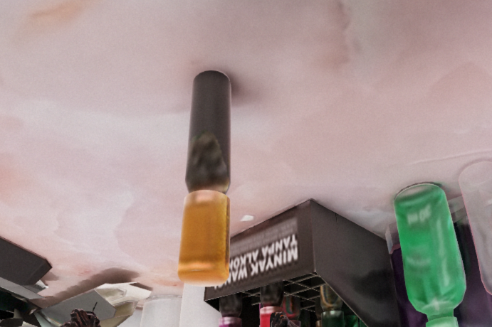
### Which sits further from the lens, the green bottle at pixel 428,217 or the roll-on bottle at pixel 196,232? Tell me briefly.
The green bottle is farther.

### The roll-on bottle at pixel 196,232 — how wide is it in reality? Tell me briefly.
16 millimeters, roughly.

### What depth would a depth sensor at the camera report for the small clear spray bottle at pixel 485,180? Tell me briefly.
I'd say 188 millimeters.

